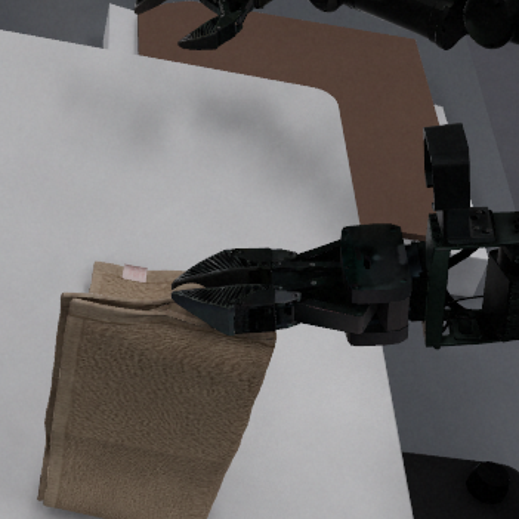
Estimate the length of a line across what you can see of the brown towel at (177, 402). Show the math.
Physical span ≈ 16.8 cm
Edge pixels: (52, 374), (249, 419)
Span in pixels = √((249 − 52)² + (419 − 374)²) = 202 px
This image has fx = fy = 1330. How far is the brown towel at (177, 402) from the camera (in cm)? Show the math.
Distance = focal length × physical span / span in pixels = 1330 × 16.8 / 202 = 110.6 cm
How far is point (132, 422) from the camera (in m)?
1.135
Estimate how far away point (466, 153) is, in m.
0.903
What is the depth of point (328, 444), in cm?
151.2
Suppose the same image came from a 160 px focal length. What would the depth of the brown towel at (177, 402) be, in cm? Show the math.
Distance = focal length × physical span / span in pixels = 160 × 16.8 / 202 = 13.3 cm
